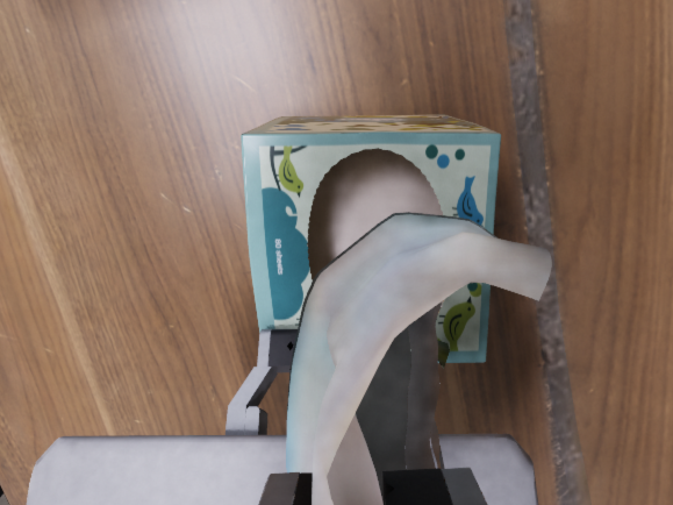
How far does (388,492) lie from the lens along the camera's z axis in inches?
3.05

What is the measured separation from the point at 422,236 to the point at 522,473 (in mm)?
135

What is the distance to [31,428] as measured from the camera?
42.6 centimetres

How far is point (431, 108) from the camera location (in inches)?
12.93

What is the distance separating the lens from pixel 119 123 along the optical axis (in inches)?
13.44

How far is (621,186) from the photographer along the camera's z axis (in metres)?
0.340

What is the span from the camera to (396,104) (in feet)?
1.078

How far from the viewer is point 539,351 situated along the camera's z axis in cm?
38.4

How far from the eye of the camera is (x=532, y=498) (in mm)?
190

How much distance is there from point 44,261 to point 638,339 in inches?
17.68

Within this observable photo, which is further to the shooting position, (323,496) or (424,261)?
(424,261)

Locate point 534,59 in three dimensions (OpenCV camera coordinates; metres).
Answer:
(0.128, -0.125, 0.315)

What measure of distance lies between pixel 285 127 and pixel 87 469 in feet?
0.537

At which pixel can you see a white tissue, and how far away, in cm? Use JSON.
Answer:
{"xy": [407, 267], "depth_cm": 8.4}

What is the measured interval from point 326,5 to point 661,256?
0.293 meters

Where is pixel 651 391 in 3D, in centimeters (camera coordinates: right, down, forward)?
(25.0, 11.0, 39.1)

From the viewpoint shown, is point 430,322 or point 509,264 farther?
point 430,322

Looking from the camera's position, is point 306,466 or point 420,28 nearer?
point 306,466
